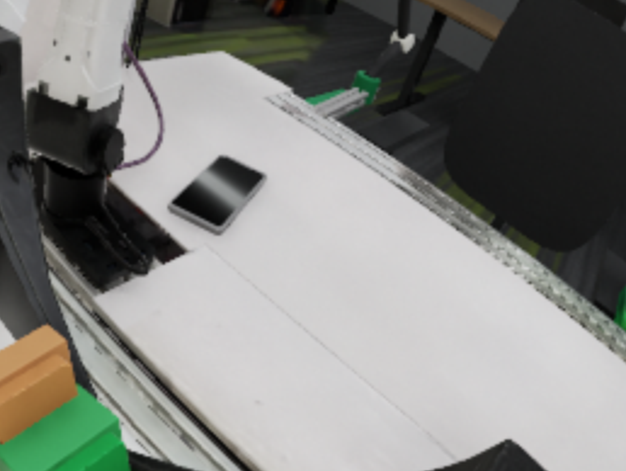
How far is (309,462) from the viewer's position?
0.425 m

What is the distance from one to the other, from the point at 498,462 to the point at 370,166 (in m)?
0.799

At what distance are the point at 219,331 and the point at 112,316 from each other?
9.9 cm

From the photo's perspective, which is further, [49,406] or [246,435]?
[246,435]

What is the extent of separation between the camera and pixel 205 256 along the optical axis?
570mm

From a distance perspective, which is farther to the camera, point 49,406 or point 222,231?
point 222,231

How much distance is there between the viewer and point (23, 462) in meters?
0.114

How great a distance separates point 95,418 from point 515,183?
4.306 feet

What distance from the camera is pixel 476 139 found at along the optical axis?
132.8cm

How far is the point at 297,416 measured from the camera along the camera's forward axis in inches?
17.97

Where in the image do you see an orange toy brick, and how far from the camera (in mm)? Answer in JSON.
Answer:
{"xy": [44, 367], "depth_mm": 126}

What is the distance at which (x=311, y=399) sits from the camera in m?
0.476

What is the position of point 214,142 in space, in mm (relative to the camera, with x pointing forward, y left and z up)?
(757, 136, 131)

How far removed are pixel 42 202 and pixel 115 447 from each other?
17.43 inches

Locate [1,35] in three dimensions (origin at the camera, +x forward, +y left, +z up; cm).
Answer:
(14.0, 9.2, 6.1)

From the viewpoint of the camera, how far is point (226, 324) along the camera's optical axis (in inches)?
20.04

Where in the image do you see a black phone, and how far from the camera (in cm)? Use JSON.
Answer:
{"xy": [226, 193], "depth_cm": 65.5}

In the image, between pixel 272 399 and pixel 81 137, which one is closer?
pixel 81 137

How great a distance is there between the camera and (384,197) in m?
0.797
